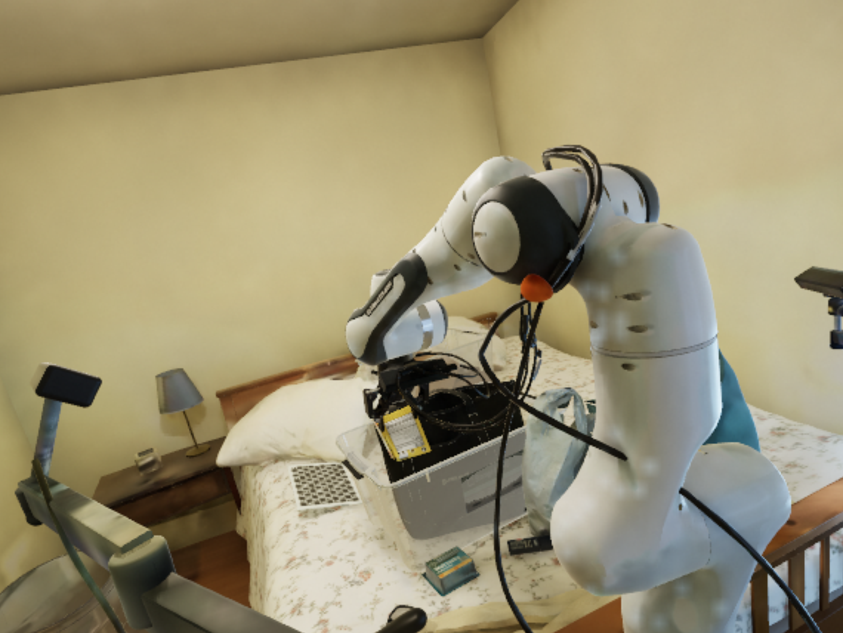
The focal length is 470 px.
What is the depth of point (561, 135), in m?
2.284
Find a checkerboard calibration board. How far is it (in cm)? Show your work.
Pixel: (327, 490)
Endpoints: (291, 488), (351, 481)
Span in the image = sqrt((351 - 291)^2 + (488 - 481)^2) = 60 px
Physical span ≈ 19.6 cm
Depth = focal length * physical span / span in the image = 470 * 19.6 / 60 = 153.5 cm
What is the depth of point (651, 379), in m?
0.413
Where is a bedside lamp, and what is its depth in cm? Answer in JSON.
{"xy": [175, 389], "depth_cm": 241.3}
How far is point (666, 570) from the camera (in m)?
0.437
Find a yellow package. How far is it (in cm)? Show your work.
Pixel: (408, 444)
Endpoints: (392, 412), (414, 456)
Span in the image = sqrt((414 - 392)^2 + (456 - 412)^2) = 49 px
Physical span ≈ 10.8 cm
Depth = focal length * physical span / span in the image = 470 * 10.8 / 49 = 103.6 cm
